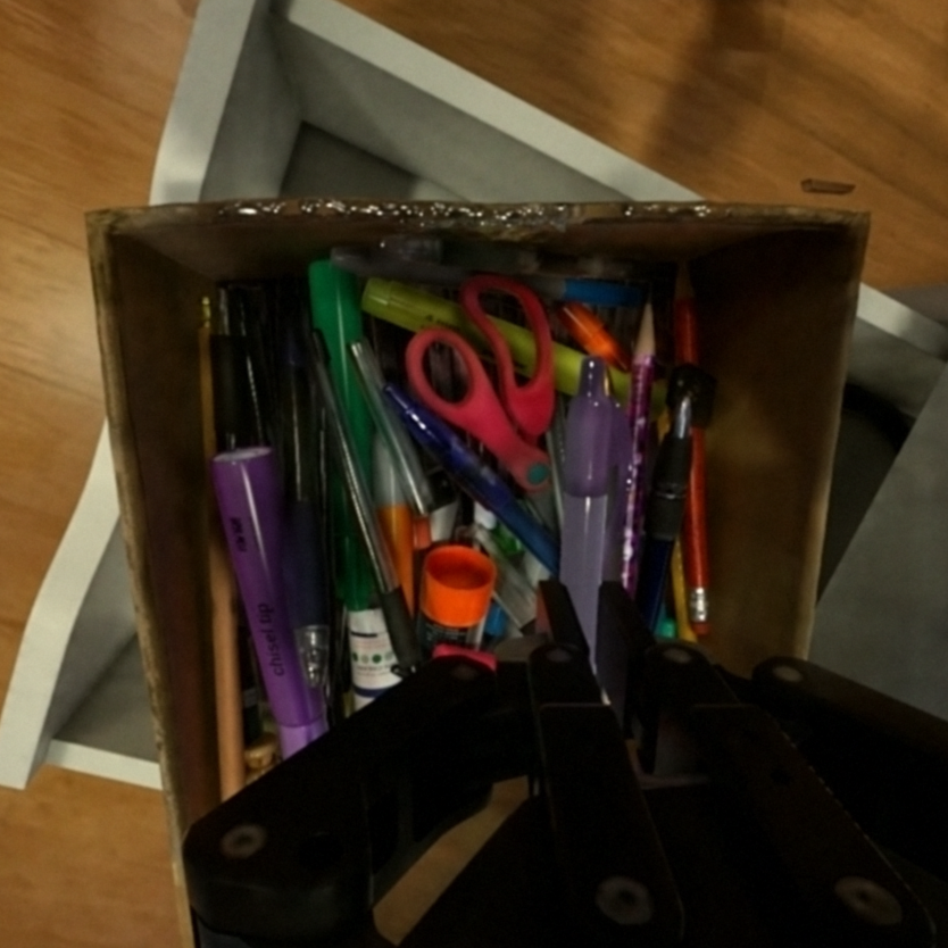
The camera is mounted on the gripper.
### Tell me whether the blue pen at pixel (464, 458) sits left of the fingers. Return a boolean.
true

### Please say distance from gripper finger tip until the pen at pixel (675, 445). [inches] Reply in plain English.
Measured from the fingertips, the pen at pixel (675, 445) is 3.4in away.

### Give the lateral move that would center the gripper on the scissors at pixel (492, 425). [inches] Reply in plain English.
The side offset from the fingertips to the scissors at pixel (492, 425) works out to 0.8in left.

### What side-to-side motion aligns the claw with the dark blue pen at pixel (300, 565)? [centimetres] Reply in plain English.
To be in line with the dark blue pen at pixel (300, 565), the fingertips should slide 7.9cm left.

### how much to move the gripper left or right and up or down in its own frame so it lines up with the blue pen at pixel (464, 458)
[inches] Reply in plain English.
Aligning the claw with the blue pen at pixel (464, 458) in the gripper frame takes 1.2in left and 1.2in up.

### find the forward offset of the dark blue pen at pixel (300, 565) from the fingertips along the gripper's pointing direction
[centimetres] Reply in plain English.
Along the tool axis, the dark blue pen at pixel (300, 565) sits beyond the tool tip by 2.9cm.

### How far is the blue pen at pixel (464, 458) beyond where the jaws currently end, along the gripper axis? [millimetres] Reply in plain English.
Ignoring sideways offset, the blue pen at pixel (464, 458) is ahead of the fingertips along the approach axis by 63mm.

